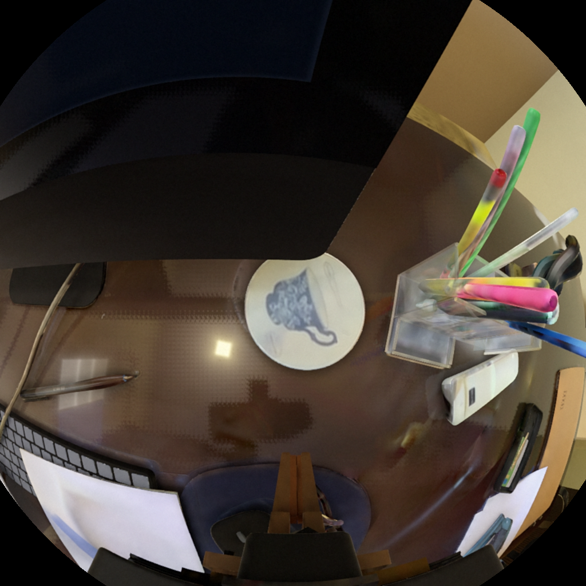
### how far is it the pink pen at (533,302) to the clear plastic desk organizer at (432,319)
~0.131 metres

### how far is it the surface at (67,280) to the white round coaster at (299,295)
~0.200 metres

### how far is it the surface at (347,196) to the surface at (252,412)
~0.165 metres

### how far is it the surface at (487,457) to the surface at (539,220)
~0.539 metres

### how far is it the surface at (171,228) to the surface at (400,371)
~0.208 metres

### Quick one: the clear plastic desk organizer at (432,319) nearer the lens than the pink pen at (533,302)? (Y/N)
N

